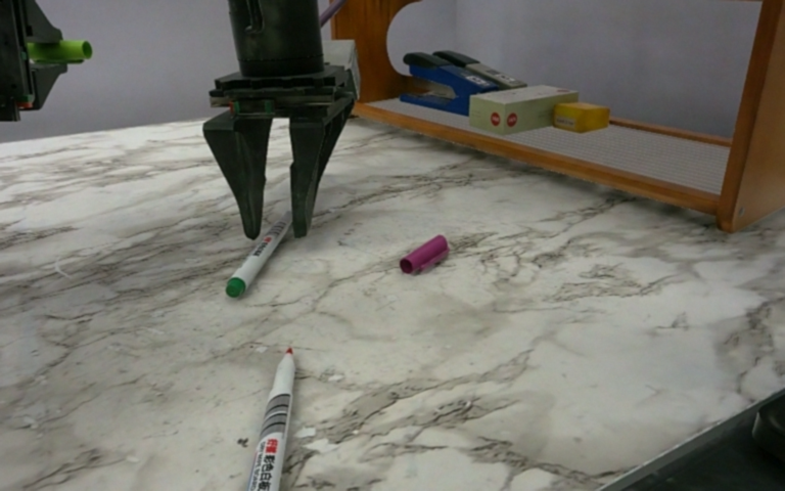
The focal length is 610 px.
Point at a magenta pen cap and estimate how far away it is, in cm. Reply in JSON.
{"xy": [423, 256], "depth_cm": 38.2}
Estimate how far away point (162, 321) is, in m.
0.332
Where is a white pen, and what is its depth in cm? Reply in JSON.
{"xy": [240, 284], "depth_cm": 35.2}
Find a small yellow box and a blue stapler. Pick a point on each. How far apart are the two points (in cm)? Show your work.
Small yellow box: pixel (569, 117), depth ≈ 62.4 cm
Blue stapler: pixel (427, 77), depth ≈ 73.7 cm
Gap in the image plane ≈ 15.6 cm
Depth gap = 73.7 − 62.4 = 11.3 cm
Straight-line distance = √(gap in the image plane² + depth gap²) = √(15.6² + 11.3²) = 19.3 cm
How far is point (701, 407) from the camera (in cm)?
26.2
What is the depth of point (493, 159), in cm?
60.8
